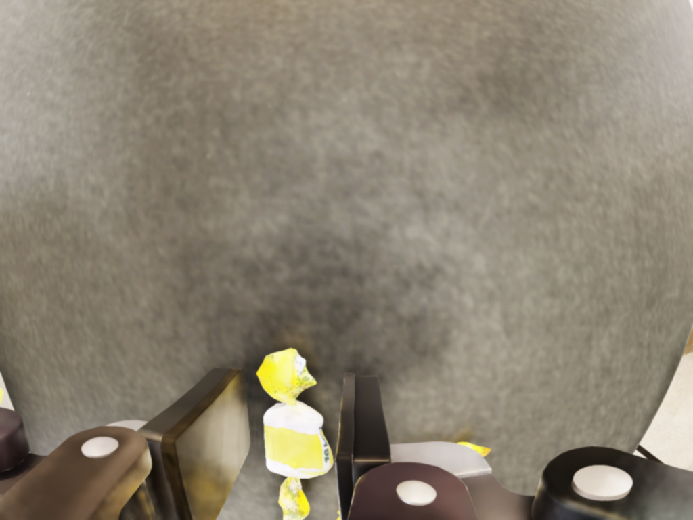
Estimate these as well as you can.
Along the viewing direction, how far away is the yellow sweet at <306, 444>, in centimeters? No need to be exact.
Maybe 8 cm.
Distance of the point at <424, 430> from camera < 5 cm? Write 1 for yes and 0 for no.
0
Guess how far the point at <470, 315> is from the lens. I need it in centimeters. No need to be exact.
Roughly 9 cm from the viewpoint.
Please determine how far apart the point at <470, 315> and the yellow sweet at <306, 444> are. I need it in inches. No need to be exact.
My estimate is 2 in.
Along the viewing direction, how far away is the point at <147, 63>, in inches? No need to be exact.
Looks like 3 in.
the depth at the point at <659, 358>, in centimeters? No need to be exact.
Roughly 9 cm.
